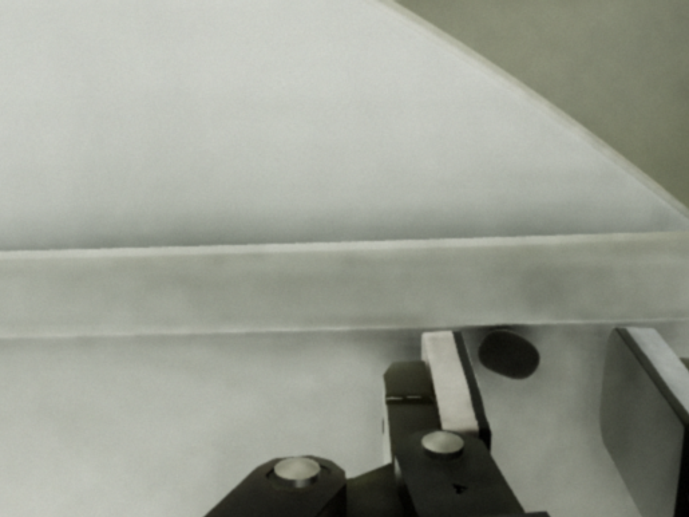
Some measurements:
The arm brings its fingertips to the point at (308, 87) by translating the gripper 38 mm left, 47 mm up and 13 mm forward.
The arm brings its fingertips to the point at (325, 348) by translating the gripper 35 mm left, 2 mm up and 9 mm forward.
